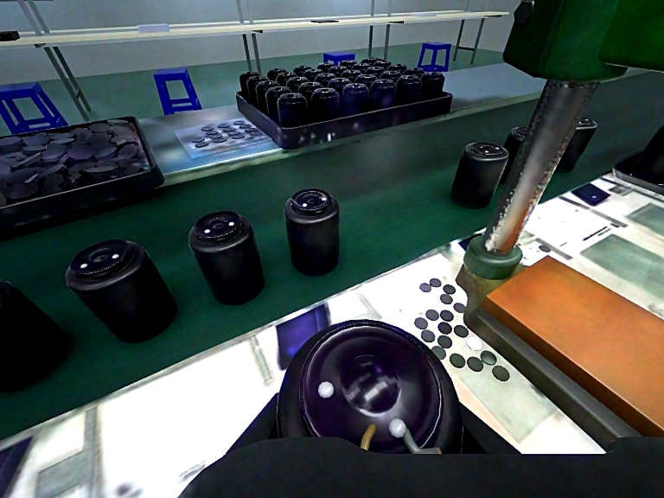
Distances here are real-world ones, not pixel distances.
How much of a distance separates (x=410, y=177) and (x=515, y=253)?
0.982 feet

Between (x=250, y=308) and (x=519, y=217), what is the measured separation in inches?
10.97

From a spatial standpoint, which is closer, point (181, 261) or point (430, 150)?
point (181, 261)

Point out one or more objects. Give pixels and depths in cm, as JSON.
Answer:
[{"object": "black round component", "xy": [408, 382], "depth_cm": 9.1}, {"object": "orange block", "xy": [616, 373], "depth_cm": 19.9}, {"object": "green press", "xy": [584, 37], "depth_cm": 16.3}]

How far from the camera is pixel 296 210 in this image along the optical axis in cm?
32.0

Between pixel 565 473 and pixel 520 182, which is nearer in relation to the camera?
pixel 565 473

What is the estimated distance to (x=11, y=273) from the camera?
365 mm

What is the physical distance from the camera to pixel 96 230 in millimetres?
431

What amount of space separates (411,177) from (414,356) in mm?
490

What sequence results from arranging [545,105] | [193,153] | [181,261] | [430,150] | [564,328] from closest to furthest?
[545,105] → [564,328] → [181,261] → [193,153] → [430,150]

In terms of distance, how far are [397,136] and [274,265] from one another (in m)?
0.504

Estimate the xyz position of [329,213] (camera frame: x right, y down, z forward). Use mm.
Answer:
(-2, -38, 307)

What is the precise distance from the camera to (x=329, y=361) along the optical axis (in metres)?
0.097

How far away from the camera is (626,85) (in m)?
1.041

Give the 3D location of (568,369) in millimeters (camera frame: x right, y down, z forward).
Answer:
(175, 89, 211)

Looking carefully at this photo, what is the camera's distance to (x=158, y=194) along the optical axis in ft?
1.671

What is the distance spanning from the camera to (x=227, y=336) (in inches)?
11.52

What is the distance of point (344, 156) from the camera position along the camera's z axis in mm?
615
